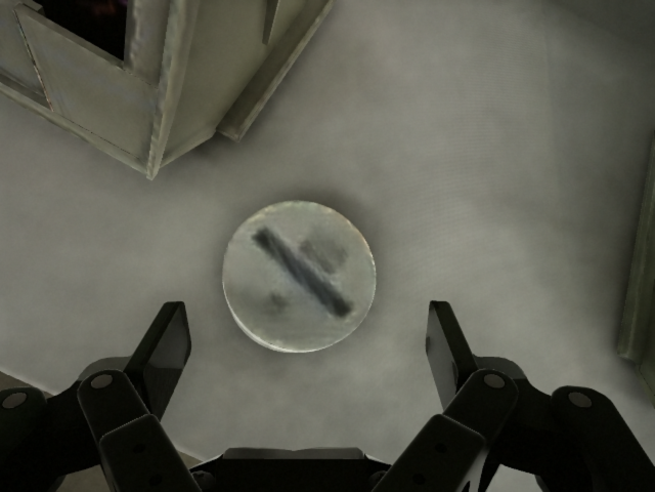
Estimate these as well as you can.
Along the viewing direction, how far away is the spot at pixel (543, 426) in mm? 105
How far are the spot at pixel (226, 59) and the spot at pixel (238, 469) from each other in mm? 160
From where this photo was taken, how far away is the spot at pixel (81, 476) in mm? 1041
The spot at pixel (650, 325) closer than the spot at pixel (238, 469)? nope
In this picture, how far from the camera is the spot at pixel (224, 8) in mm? 161
